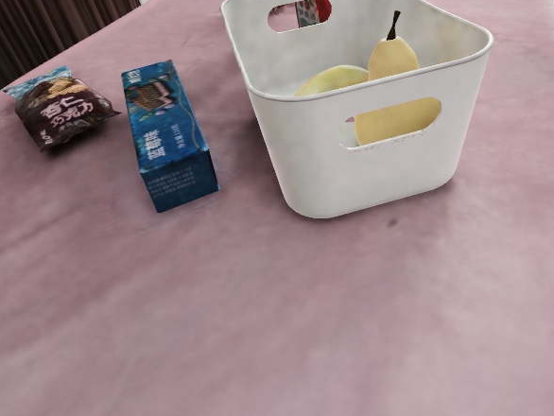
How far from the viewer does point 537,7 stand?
0.53 m

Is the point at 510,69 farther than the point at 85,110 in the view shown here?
No

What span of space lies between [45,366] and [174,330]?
8.0 centimetres

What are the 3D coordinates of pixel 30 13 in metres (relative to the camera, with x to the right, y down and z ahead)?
(-0.412, -0.327, 0.705)

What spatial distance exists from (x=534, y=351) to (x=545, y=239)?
8.4 centimetres

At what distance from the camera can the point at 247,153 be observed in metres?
0.40

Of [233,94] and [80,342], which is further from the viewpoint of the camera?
[233,94]

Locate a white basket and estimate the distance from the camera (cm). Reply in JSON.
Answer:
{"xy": [309, 164], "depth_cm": 26.5}

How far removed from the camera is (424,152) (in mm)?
277

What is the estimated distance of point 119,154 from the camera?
0.43m

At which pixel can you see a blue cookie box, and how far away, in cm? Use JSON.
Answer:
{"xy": [176, 167], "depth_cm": 32.9}

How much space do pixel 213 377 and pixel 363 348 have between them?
0.09m

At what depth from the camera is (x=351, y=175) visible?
0.28 meters

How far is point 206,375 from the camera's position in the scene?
0.786 ft

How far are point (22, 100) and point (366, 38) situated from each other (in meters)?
0.42

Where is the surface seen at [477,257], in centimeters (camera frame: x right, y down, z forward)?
(13.3, 3.3, 26.3)

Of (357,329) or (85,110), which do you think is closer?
(357,329)

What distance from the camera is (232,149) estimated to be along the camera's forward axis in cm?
40.4

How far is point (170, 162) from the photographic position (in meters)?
0.33
